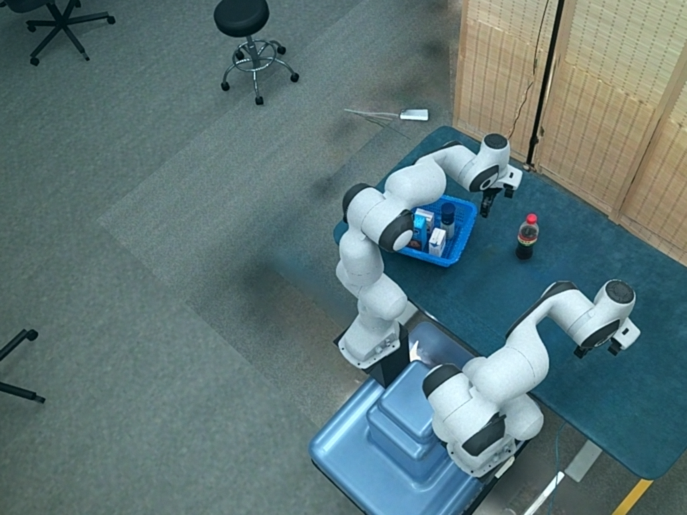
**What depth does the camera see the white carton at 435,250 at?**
about 2.3 meters

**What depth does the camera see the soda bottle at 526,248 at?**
about 2.2 meters

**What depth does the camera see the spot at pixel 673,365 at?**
about 2.1 meters

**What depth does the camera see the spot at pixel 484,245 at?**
about 2.4 meters

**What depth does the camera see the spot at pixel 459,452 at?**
about 2.0 meters

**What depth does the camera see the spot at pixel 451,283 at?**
about 2.3 meters

